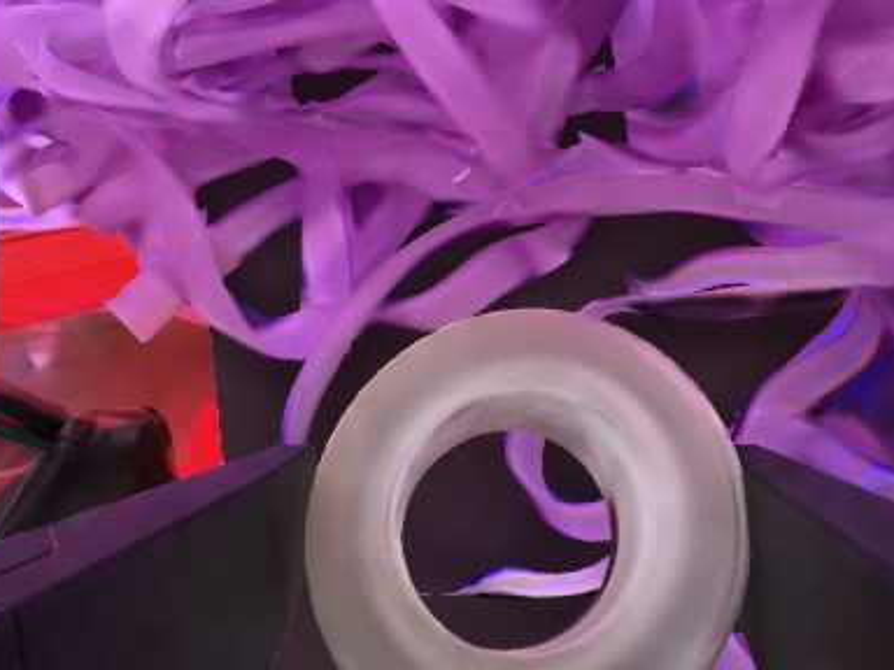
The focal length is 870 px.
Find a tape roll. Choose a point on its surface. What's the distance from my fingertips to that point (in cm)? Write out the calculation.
Where the fingertips would meet: at (506, 488), depth ≈ 10.8 cm
Tape roll: at (613, 433), depth ≈ 9.8 cm
Forward = object depth − fingertip depth = 9.8 − 10.8 = -1.0 cm
Right of the fingertips ≈ 1.3 cm
Down from the fingertips ≈ -0.8 cm
Total distance = √(forward² + right² + down²) = √((-1.0)² + 1.3² + (-0.8)²) = 1.8 cm
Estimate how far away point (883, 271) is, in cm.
14.9
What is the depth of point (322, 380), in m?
0.148
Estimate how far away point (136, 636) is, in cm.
6.8
